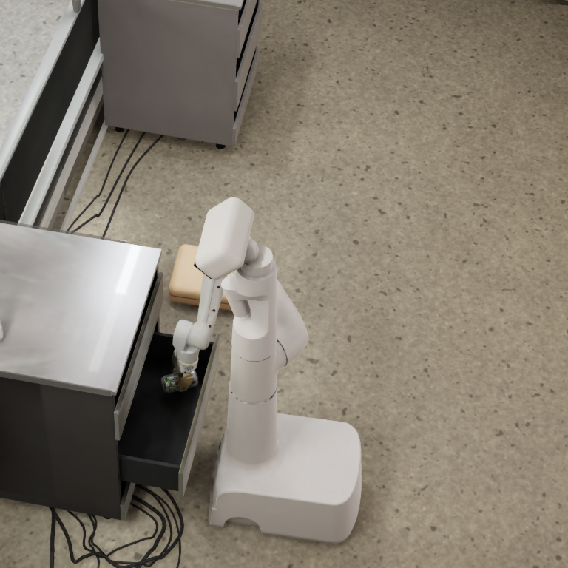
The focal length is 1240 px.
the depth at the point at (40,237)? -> 4.11 m
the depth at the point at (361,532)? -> 4.40 m
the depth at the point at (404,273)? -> 5.22 m
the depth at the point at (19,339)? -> 3.83 m
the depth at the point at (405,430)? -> 4.70 m
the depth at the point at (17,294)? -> 3.95 m
